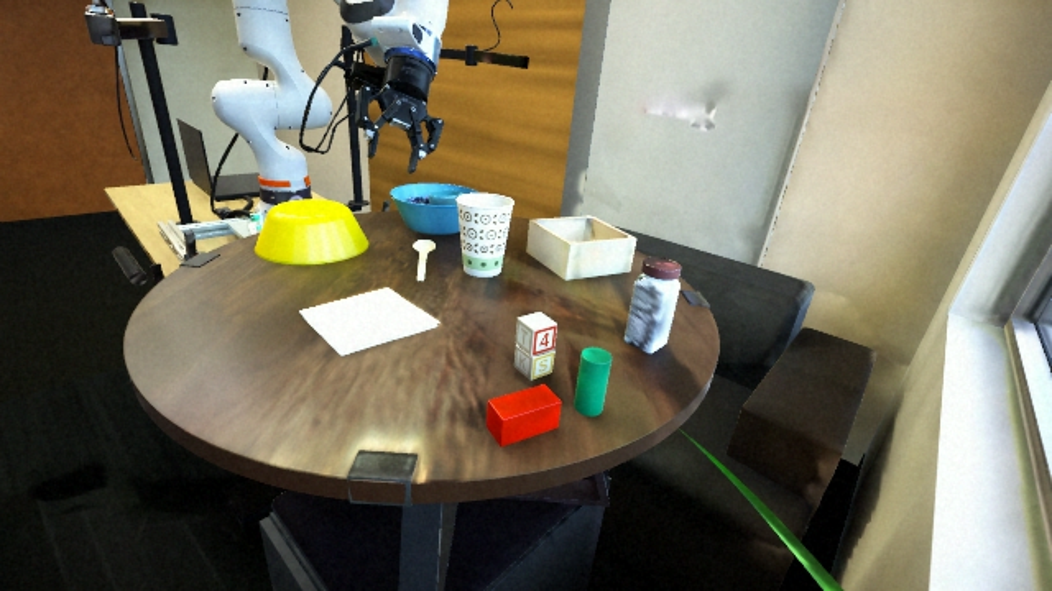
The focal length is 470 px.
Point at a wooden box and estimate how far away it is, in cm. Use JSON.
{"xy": [549, 245], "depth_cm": 76.7}
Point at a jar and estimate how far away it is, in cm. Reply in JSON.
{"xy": [646, 334], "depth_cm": 55.6}
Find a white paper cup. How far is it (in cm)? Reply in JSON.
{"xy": [492, 209], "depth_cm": 66.9}
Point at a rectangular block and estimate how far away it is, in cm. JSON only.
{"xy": [541, 409], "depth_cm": 40.8}
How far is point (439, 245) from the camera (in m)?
0.840
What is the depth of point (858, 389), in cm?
136.9
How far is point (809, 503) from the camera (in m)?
1.194
